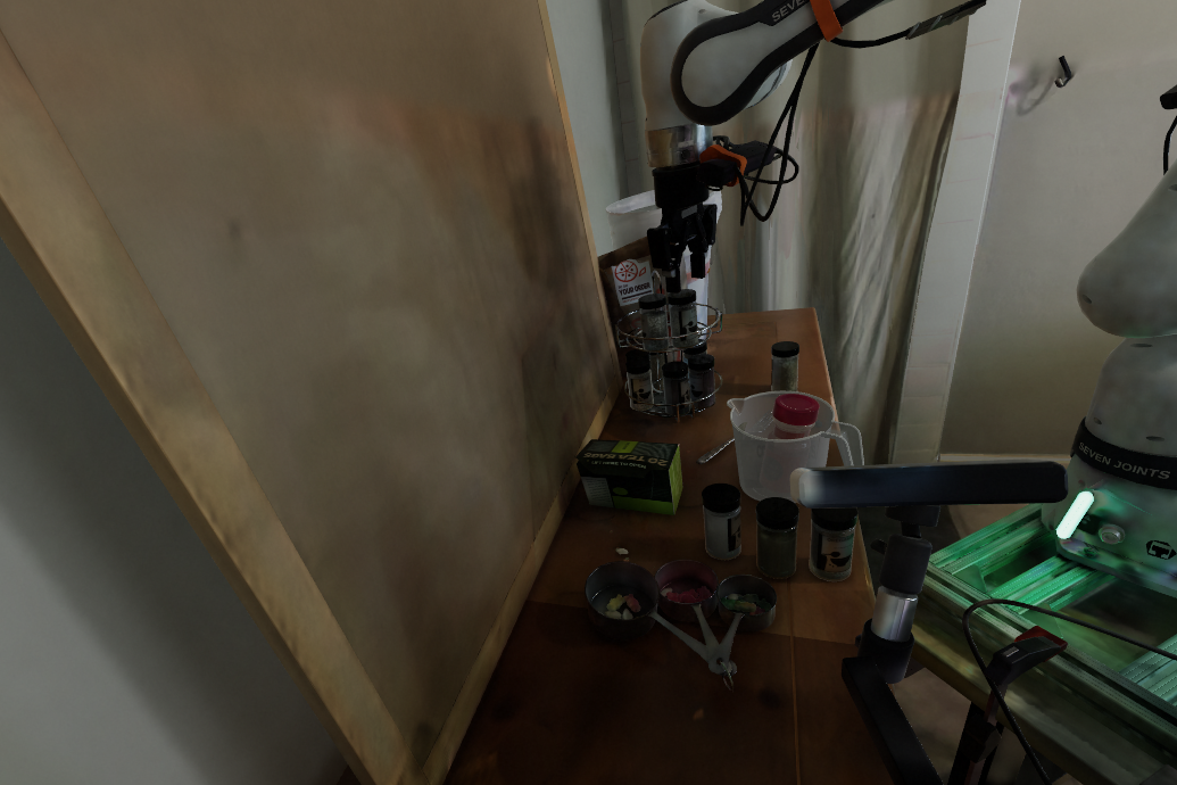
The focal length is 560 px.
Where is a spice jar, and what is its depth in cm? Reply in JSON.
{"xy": [720, 509], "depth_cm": 67.4}
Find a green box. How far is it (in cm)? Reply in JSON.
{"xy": [620, 467], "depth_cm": 79.2}
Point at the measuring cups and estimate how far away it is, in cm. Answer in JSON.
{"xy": [626, 577], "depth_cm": 69.2}
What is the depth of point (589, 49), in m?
1.499
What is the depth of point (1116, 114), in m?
1.436
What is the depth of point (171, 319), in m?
0.324
